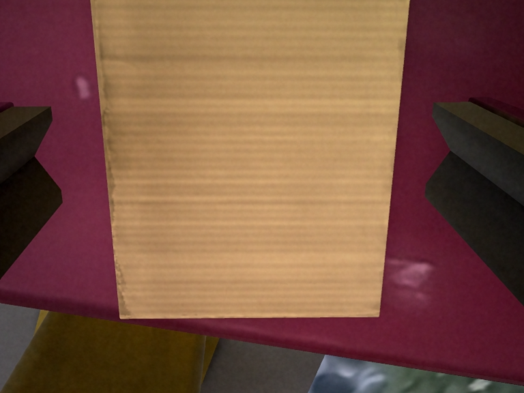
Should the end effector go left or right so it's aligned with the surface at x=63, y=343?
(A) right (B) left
B
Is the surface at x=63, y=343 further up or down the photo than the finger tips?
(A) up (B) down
B
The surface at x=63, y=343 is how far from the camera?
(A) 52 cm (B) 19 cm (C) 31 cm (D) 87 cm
A
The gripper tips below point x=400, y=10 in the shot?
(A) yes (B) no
A
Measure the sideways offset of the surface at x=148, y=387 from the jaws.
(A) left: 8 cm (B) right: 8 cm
A
